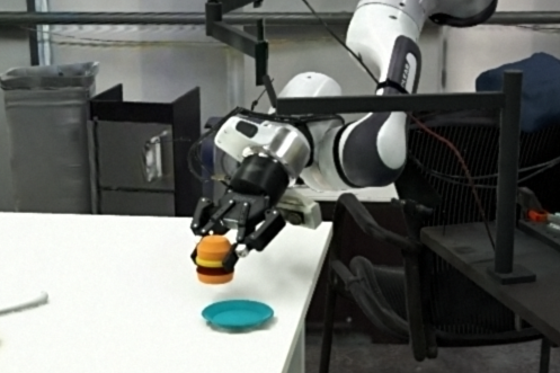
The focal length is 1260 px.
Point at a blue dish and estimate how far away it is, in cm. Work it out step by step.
Location: (227, 311)
Opposite edges: (200, 314), (273, 314)
Apparent size = 273 - 200 = 73 px
Real size ≈ 9.7 cm
Depth = focal length × real size / apparent size = 1260 × 9.7 / 73 = 167.4 cm
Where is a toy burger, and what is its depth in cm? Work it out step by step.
Location: (219, 248)
Opposite edges: (215, 235), (215, 285)
Apparent size = 285 - 235 = 50 px
Real size ≈ 6.8 cm
Depth = focal length × real size / apparent size = 1260 × 6.8 / 50 = 171.4 cm
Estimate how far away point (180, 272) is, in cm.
188.2
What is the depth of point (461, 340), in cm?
273.9
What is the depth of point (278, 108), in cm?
167.5
